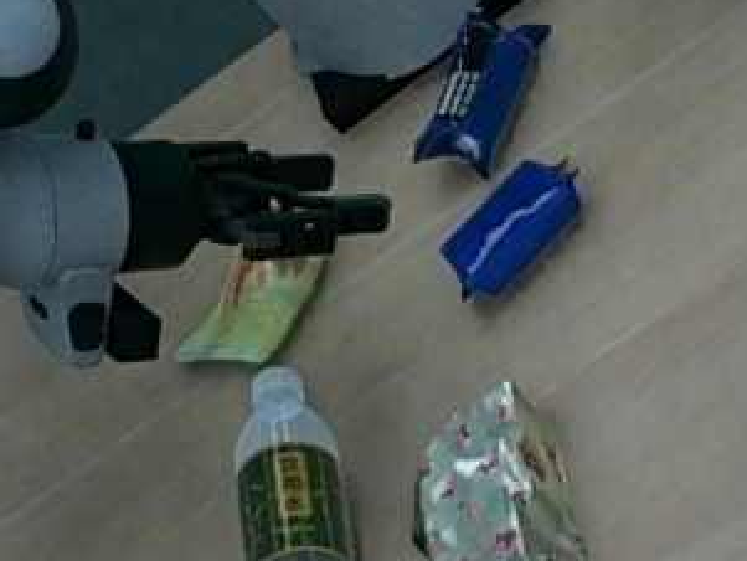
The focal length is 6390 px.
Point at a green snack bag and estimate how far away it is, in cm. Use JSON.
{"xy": [261, 301], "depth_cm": 390.8}
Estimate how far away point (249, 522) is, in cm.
373.3
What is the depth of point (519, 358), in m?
3.767
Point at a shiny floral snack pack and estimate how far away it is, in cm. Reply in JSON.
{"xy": [507, 455], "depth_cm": 366.8}
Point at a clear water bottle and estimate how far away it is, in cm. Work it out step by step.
Pixel: (294, 505)
Edge pixels: (241, 532), (349, 519)
Apparent span = √((349 - 241)² + (532 - 519)²) = 109 px
Actual span ≈ 6.4 cm
Distance from the camera = focal length · actual span / apparent span = 6390 · 6.4 / 109 = 375.2 cm
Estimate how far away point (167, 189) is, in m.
3.627
